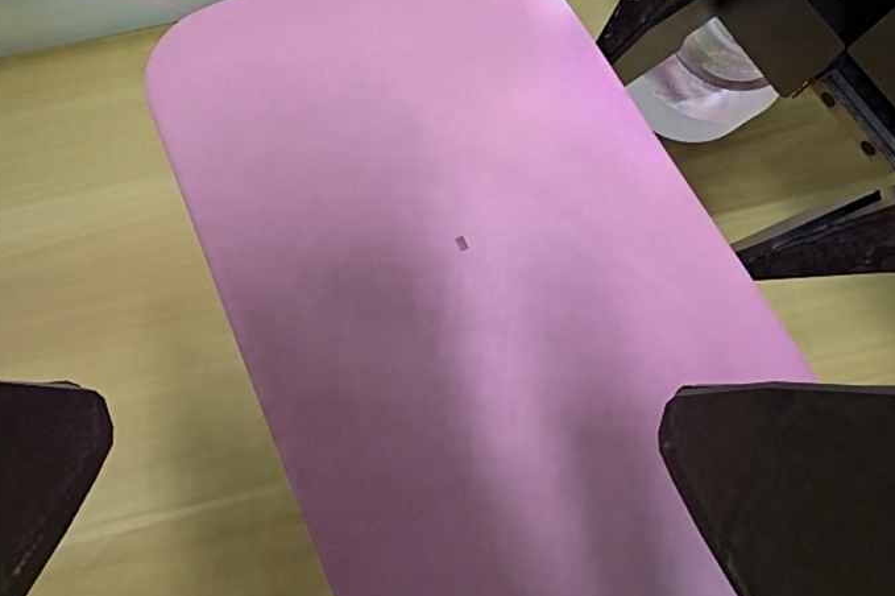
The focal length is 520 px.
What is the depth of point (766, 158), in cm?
28.5
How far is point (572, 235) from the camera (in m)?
0.13
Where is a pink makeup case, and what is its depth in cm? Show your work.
Location: (550, 240)
Endpoints: (262, 411), (718, 228)
Size in the image = √((718 - 262)² + (411 - 228)²) = 491 px
Physical size ≈ 11.8 cm
Depth = focal length × physical size / size in the image = 520 × 11.8 / 491 = 12.5 cm
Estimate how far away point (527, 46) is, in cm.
14.4
